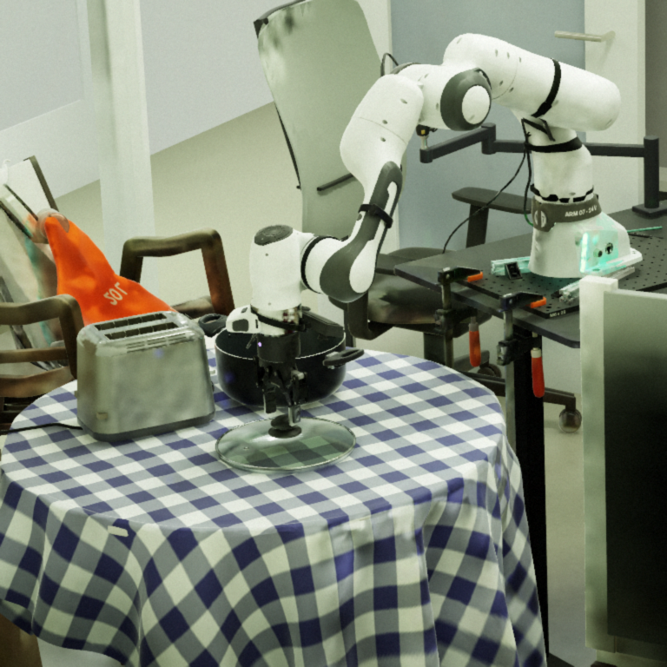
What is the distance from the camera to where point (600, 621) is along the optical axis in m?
3.696

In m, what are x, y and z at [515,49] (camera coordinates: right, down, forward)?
(0.330, -0.515, 4.641)

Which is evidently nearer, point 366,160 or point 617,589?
point 617,589

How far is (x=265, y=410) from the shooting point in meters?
4.515

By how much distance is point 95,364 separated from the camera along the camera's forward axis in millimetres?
4524

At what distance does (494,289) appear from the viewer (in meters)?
4.877

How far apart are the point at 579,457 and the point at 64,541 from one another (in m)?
2.333

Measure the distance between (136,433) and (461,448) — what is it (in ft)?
1.917

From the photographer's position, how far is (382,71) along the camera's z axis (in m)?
4.585

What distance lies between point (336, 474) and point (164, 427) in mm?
378

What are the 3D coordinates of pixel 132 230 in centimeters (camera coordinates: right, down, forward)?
(-48.8, -25.0, 621.2)

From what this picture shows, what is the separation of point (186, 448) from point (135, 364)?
175 mm

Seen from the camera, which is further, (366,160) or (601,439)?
(366,160)

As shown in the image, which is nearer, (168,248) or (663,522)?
(663,522)

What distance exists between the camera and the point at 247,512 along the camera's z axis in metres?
4.243

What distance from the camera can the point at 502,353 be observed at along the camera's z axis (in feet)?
15.582

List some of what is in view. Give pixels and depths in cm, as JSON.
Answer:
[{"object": "silver toaster", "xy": [151, 365], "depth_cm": 454.3}, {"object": "glass pot lid", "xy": [252, 440], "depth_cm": 447.3}, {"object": "chair", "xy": [175, 242], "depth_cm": 562.7}]

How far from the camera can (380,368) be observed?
4865 millimetres
